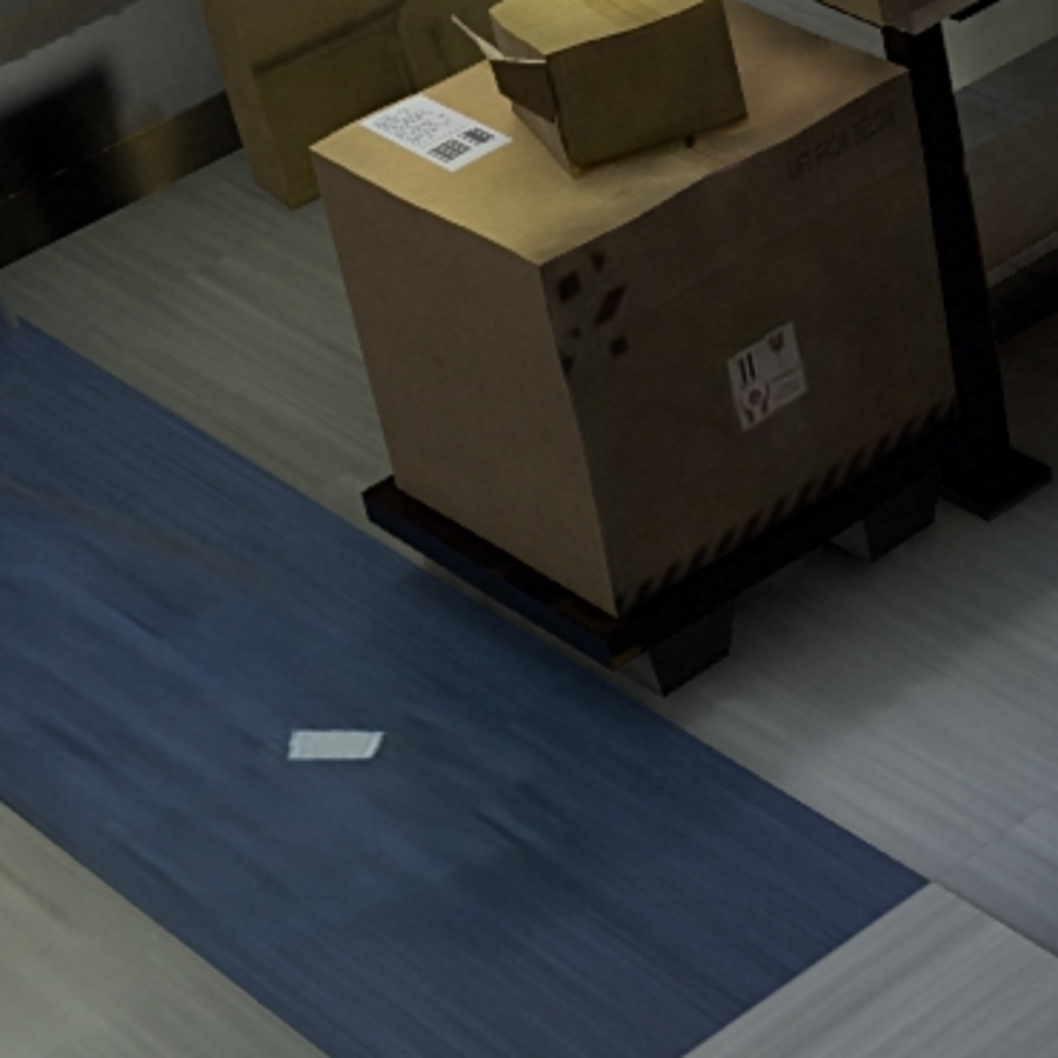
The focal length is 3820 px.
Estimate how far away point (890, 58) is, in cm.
443.8
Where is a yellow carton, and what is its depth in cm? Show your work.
Location: (636, 44)
Opposite edges: (512, 106), (726, 19)
Size in pixels = sqrt((726 - 512)**2 + (106 - 19)**2) = 231 px
True size ~ 25.6 cm
Depth = focal length * true size / size in pixels = 3820 * 25.6 / 231 = 423.3 cm
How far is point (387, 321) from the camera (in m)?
4.479
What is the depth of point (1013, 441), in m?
4.857
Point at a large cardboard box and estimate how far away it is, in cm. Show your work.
Location: (507, 333)
Opposite edges: (372, 392), (942, 307)
Size in pixels = sqrt((942 - 372)**2 + (392 - 307)**2) = 576 px
True size ~ 69.0 cm
Depth = focal length * true size / size in pixels = 3820 * 69.0 / 576 = 457.6 cm
